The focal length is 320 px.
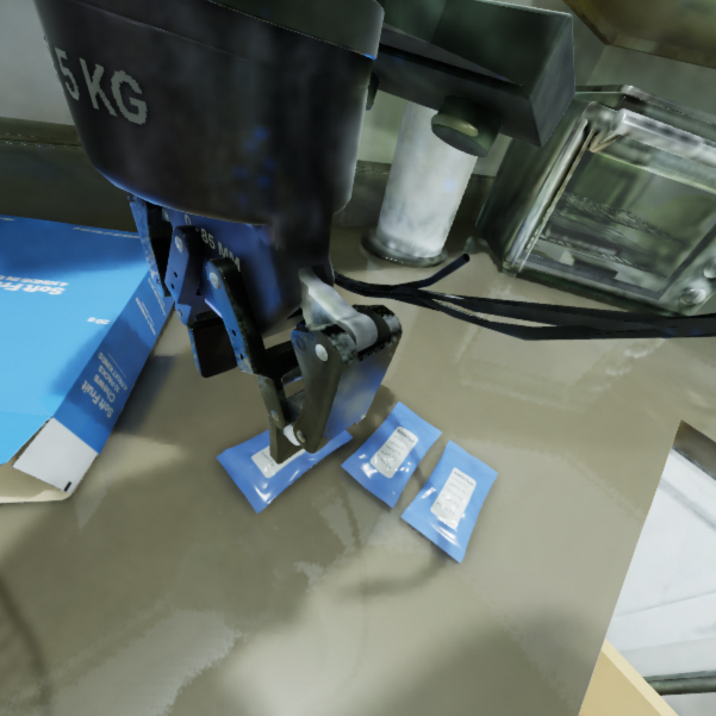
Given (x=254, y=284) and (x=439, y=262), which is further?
(x=439, y=262)

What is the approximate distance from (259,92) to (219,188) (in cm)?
2.2

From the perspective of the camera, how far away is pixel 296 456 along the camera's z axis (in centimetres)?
24.6

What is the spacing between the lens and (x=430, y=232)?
1.747 feet

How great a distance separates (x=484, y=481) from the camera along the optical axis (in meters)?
0.257

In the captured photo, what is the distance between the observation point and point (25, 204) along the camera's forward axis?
0.379 meters

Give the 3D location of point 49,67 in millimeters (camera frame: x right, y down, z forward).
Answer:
(-285, -274, 345)

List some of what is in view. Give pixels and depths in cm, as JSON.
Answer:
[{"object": "silver toaster oven", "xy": [667, 197], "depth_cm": 49.7}, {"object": "paper towel holder", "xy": [380, 250], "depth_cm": 55.2}]

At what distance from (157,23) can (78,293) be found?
0.271m

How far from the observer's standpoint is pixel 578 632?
0.194 meters

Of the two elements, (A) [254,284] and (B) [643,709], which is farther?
(B) [643,709]

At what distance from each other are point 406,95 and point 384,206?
430 mm

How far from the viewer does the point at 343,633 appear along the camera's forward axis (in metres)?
0.180

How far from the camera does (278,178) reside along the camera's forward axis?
0.268 ft

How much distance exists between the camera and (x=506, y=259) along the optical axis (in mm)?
604

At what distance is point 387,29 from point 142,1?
7.7 centimetres

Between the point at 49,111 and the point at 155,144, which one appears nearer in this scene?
the point at 155,144

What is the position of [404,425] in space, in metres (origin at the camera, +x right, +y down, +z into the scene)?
(0.046, 0.062, 0.283)
